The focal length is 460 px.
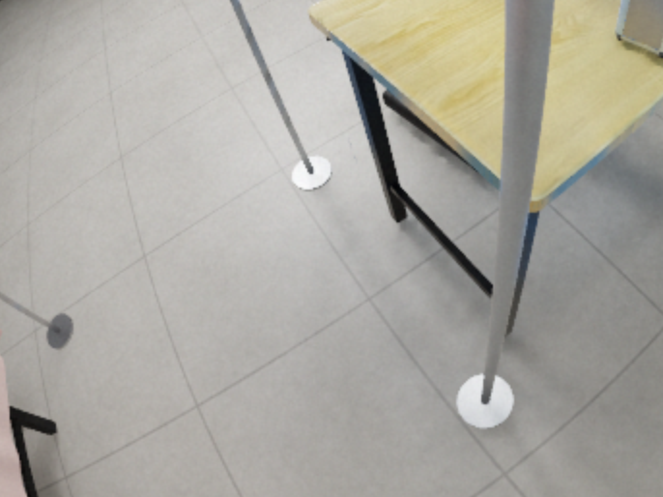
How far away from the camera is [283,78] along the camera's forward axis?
73.43 inches

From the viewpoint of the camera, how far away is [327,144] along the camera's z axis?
160.7 cm

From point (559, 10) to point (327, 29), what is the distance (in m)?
0.409

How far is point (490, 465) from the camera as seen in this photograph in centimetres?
98.5

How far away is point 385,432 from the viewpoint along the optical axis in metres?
1.098

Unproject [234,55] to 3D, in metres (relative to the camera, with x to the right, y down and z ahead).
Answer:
(-0.498, -0.920, 2.062)

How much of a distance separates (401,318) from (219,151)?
3.236ft

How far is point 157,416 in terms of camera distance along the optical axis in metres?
1.278

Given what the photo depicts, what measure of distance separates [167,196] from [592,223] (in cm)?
150.2

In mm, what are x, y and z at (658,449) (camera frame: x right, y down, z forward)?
(764, 544, 854)

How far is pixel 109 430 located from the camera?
1.293 m

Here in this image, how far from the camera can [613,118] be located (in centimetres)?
49.2

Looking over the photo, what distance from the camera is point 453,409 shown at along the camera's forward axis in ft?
3.534

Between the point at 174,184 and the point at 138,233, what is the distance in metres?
0.239

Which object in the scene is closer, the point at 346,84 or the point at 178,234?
the point at 178,234

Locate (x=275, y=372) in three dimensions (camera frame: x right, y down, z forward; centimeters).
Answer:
(-16.2, 34.9, 125.5)

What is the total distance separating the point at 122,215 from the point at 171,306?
514 millimetres

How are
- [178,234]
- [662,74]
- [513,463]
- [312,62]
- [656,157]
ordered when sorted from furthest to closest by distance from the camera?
[312,62]
[178,234]
[656,157]
[513,463]
[662,74]

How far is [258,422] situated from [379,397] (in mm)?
342

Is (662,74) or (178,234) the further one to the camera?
(178,234)

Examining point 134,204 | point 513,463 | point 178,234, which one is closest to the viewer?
point 513,463

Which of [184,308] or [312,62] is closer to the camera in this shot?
[184,308]

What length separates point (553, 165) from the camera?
488 mm
